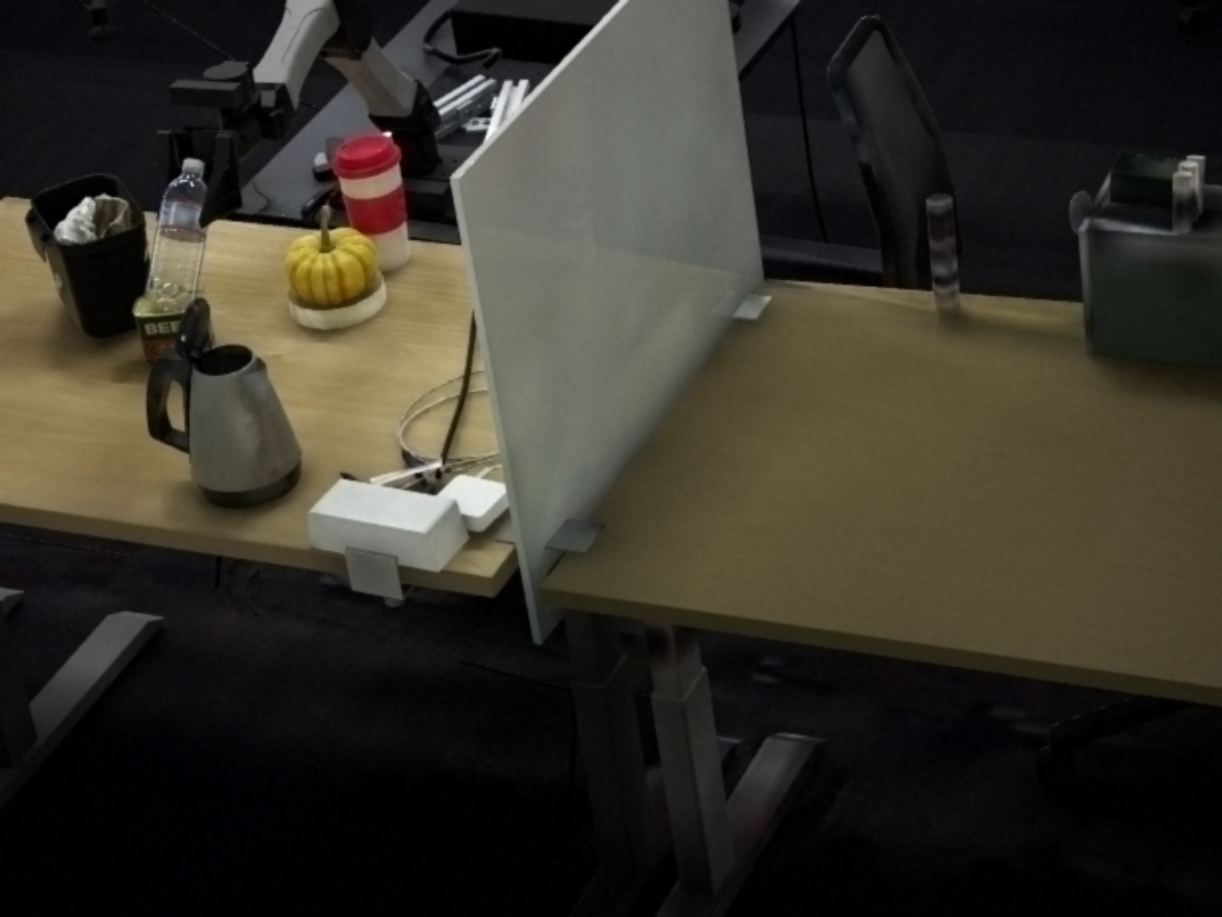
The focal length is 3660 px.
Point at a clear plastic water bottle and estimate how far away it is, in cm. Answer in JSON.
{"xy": [174, 223], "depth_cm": 463.2}
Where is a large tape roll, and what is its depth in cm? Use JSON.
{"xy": [322, 319], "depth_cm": 498.9}
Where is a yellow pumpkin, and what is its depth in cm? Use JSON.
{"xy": [352, 255], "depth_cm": 497.7}
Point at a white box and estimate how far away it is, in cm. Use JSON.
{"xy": [368, 518], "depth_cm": 447.9}
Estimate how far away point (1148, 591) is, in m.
4.235
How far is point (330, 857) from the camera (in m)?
5.248
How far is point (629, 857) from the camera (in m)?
5.020
